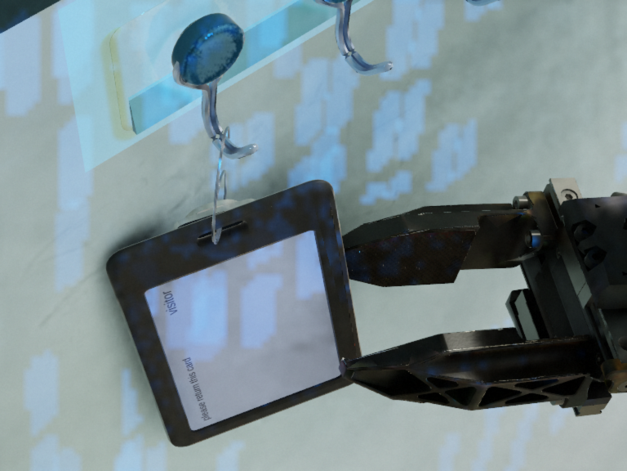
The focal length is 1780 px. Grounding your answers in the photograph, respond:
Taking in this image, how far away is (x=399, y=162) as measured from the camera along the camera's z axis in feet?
1.87

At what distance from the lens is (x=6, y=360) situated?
49.7 centimetres

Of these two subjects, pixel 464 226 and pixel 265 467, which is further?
pixel 265 467

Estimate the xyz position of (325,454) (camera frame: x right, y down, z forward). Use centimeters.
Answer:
(0.5, 8.6, 70.2)

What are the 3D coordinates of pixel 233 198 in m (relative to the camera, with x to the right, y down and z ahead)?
(-0.023, -0.011, 0.518)

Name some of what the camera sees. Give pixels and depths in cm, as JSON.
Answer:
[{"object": "badge holder", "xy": [260, 272], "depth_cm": 52.0}]

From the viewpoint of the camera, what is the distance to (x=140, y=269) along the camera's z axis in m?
0.50

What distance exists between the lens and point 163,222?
19.75 inches

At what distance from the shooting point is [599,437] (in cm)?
93.8

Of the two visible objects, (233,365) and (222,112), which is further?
(233,365)

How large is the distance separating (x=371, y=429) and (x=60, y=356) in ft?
0.74

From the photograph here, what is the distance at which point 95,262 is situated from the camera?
1.616 feet

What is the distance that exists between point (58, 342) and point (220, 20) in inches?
4.68

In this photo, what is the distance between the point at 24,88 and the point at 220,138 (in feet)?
0.23

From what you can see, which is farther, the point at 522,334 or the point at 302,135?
the point at 522,334

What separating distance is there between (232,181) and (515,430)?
0.36 meters

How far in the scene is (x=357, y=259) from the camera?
0.55m

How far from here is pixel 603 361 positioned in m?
0.54
